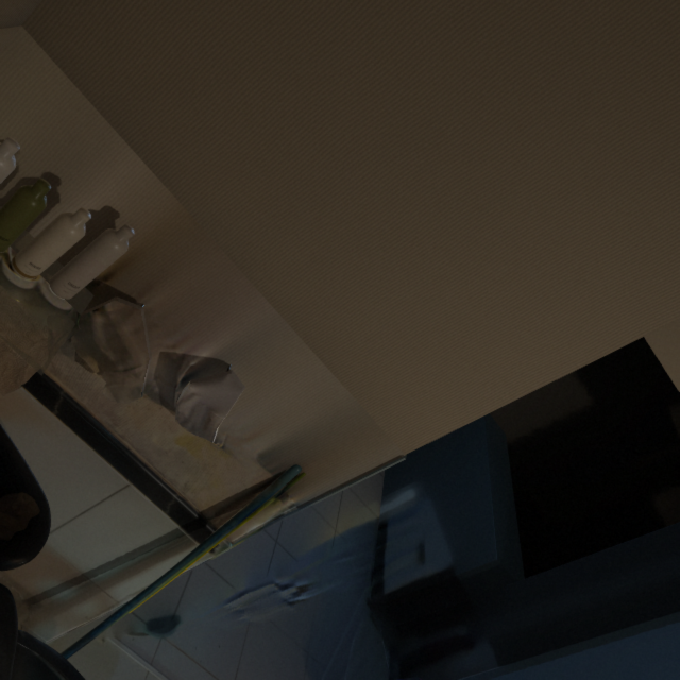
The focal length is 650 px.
Which sits closer to the camera, the tall bottle located at [92, 261] or the teal pole located at [227, 529], in this frame?
Answer: the tall bottle
Which sits closer to the camera, the greyish cloth located at [204, 404] or the green bottle located at [21, 213], in this frame?
Answer: the green bottle
Which sits closer to the camera, the curved black shell located at [16, 477] or the cream bottle located at [28, 257], in this frame?
Answer: the cream bottle
Which sits closer to the camera, point [4, 517] or point [287, 156], in this frame?
Answer: point [287, 156]
Which sits closer to the camera, point [288, 24] or point [532, 312], in this frame?
Answer: point [288, 24]
How far does the camera sit from point [20, 363]? Give it in metres.
Answer: 1.23 m
Say whether the patterned cloth located at [24, 320] is located less than 0.81 m from the camera that shot this. (Y/N)
Answer: N
